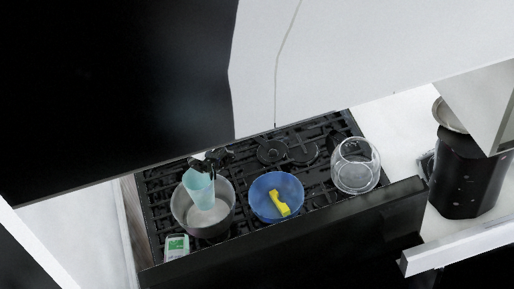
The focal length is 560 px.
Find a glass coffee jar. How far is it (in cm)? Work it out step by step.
Pixel: (347, 175)
Edges: (330, 164), (380, 155)
Span in the image = √((380 - 330)² + (164 - 155)²) = 51 px
Physical span ≈ 14.7 cm
Distance = focal length · physical span / span in the image = 560 · 14.7 / 51 = 161.4 cm
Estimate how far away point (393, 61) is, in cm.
88.7
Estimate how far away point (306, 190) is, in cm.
180.9
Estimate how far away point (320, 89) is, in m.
0.885
